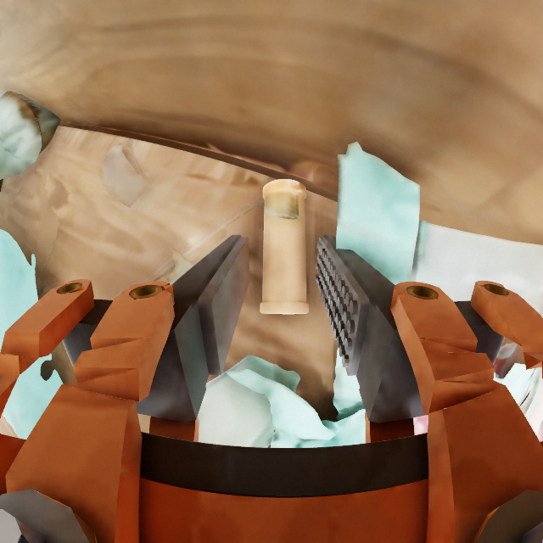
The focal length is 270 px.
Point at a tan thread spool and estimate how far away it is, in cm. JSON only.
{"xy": [287, 254], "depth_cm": 10.8}
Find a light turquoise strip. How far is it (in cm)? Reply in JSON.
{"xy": [377, 187], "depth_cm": 8.5}
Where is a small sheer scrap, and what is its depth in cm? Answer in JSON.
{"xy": [121, 185], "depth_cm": 14.8}
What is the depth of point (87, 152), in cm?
16.3
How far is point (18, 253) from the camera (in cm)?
12.7
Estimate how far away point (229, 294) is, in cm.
7.1
